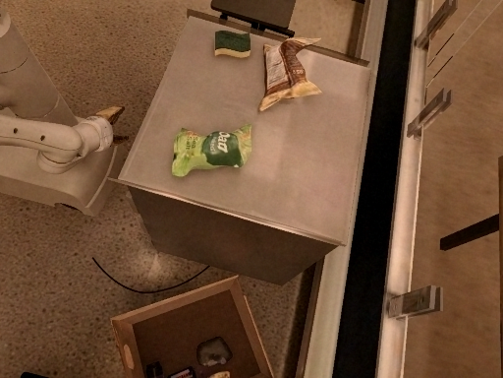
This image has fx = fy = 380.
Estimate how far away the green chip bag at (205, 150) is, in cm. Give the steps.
Actual size: about 20.1 cm
Edges: (174, 153), (251, 148)
Size in the image = sqrt((251 - 174)^2 + (153 - 148)^2) = 77 px
Distance = focal length * actual size / size in the image = 380 * 20.1 / 77 = 99.2 cm
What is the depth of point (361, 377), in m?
1.048
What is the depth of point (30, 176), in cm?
153.7
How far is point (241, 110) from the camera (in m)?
1.106
